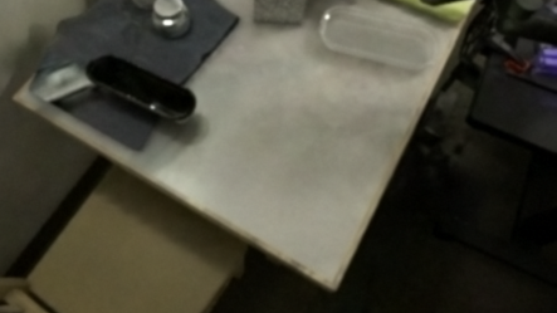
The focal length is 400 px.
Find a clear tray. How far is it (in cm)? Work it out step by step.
Pixel: (369, 40)
Edge pixels: (320, 24), (439, 51)
Span in the image = sqrt((439 - 320)^2 + (51 - 24)^2) = 122 px
True span: about 25.4 cm
Distance from the camera = focal length * true span / span in the image = 400 * 25.4 / 122 = 83.3 cm
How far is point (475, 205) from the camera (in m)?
1.485
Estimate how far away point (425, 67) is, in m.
0.841
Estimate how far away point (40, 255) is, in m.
1.457
